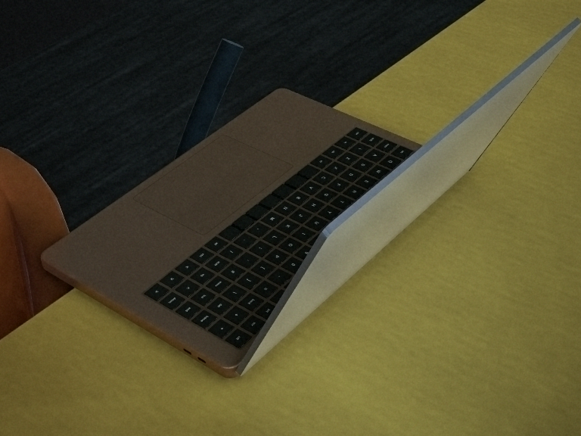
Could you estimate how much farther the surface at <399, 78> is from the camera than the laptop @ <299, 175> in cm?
14.9cm
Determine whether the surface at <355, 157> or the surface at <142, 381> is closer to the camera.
the surface at <142, 381>
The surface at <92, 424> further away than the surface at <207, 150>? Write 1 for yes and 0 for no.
0
